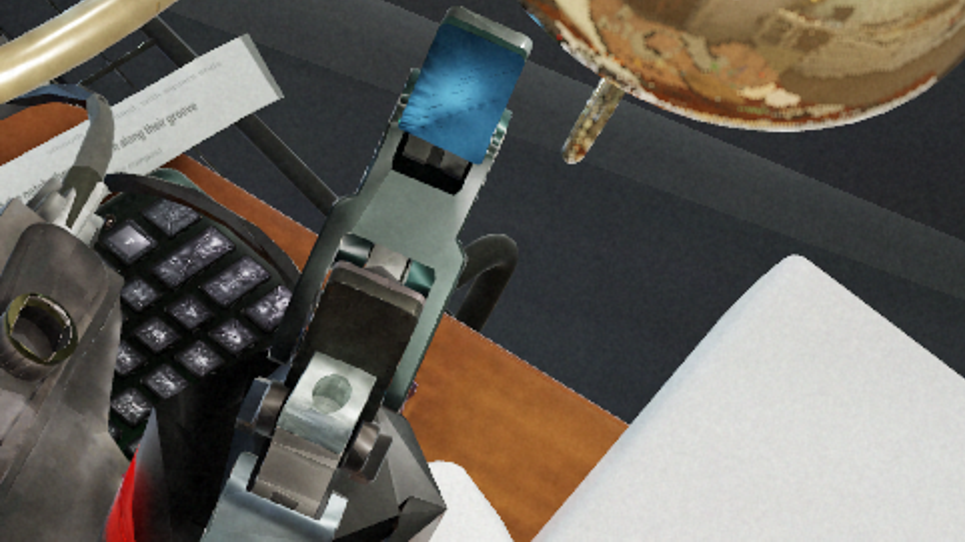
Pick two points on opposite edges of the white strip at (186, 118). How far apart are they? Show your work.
Actual size ~ 3.0 cm
Edges: (163, 78), (199, 141)
Apparent size = sqrt((199 - 163)**2 + (141 - 78)**2) = 73 px
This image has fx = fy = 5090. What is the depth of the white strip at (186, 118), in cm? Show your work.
Depth = focal length * actual size / apparent size = 5090 * 3.0 / 73 = 209.2 cm
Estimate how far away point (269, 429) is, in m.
1.14
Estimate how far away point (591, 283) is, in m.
3.12
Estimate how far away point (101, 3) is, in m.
0.91
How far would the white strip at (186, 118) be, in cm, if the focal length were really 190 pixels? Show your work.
Depth = focal length * actual size / apparent size = 190 * 3.0 / 73 = 7.8 cm
